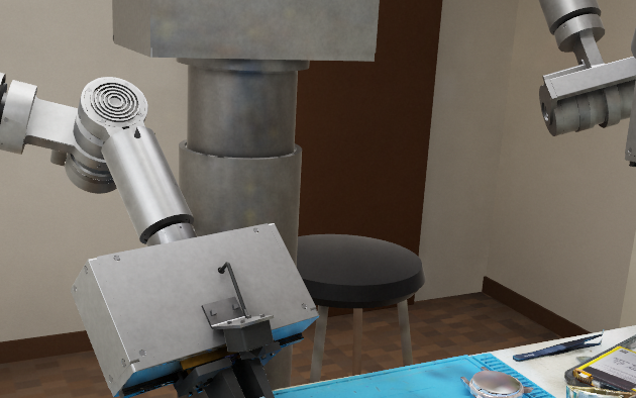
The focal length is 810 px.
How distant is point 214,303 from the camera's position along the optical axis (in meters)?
0.557

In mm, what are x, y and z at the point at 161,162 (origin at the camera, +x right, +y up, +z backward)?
(-117, 27, -608)

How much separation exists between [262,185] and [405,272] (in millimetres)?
710

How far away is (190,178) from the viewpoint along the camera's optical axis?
999 mm

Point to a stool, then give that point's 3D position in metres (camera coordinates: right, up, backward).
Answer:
(393, 272), at (0.152, -0.148, -1.621)

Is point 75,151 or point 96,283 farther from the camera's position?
point 75,151

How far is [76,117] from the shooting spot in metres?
0.644

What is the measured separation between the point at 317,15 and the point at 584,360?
49.0cm

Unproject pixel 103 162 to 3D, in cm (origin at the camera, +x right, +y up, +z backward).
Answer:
(-17.1, 2.9, -65.2)

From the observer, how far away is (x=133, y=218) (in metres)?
0.594

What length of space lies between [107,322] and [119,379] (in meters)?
0.037

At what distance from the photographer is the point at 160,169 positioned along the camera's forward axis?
0.603 m

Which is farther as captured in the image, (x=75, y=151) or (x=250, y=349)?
(x=75, y=151)

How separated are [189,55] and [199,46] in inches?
0.57

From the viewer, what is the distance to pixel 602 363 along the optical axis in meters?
0.708

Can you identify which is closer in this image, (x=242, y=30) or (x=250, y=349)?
(x=250, y=349)

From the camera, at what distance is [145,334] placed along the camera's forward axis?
52.1 centimetres

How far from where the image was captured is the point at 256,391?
0.553 meters
